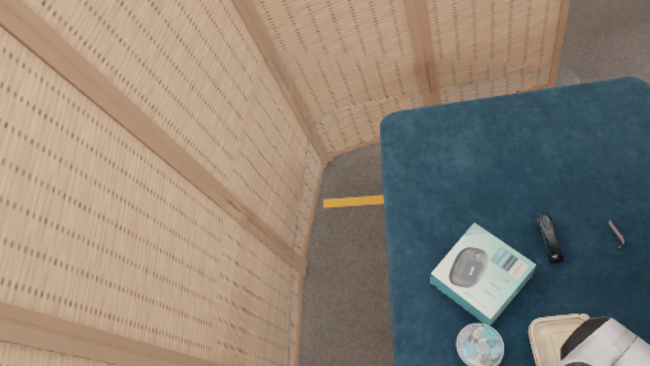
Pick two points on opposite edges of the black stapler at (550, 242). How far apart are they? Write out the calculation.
Physical size ≈ 12.2 cm
Endpoints: (542, 212), (556, 263)
Size in pixels = √((556 − 542)² + (263 − 212)²) = 53 px
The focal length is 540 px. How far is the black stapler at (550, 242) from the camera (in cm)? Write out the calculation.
Distance = focal length × physical size ÷ size in pixels = 540 × 12.2 ÷ 53 = 124.3 cm
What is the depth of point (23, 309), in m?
0.867
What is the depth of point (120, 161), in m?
1.174
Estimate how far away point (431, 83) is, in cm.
206.6
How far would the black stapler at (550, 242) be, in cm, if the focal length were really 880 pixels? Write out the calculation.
Distance = focal length × physical size ÷ size in pixels = 880 × 12.2 ÷ 53 = 202.6 cm
